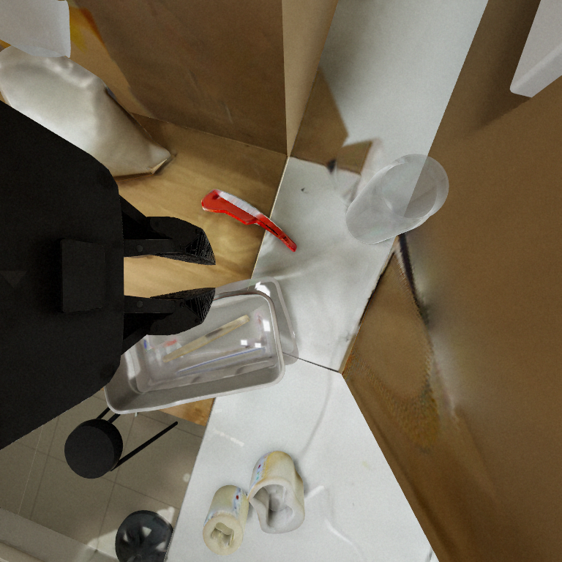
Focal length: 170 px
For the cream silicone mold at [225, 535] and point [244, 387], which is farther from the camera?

The cream silicone mold at [225, 535] is the farther one.

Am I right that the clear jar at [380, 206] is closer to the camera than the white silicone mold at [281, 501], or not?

yes

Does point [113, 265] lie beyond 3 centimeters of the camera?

yes

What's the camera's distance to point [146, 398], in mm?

The camera is 250 millimeters from point [146, 398].

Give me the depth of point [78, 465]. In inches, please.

Depth: 28.5 inches.

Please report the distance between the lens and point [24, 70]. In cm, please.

18.3 centimeters from the camera.

